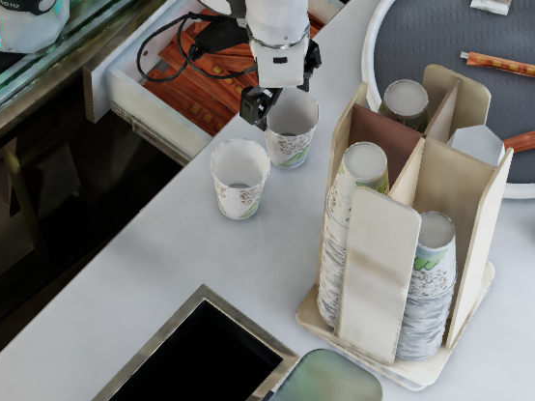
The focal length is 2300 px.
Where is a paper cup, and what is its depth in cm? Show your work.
Position in the image: (238, 171)
Endpoints: (213, 178), (266, 178)
Size in pixels = 266 - 213 = 53 px
Physical size ≈ 7.7 cm
Distance from the camera = focal length * physical size / size in pixels = 2300 * 7.7 / 53 = 334.2 cm
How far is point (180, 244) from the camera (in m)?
3.435
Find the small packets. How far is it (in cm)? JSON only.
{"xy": [480, 2], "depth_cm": 362.5}
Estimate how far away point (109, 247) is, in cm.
343.0
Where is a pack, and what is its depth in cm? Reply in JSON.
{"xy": [173, 96], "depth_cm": 372.1}
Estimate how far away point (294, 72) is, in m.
3.229
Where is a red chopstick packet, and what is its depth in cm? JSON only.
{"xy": [498, 65], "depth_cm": 357.1}
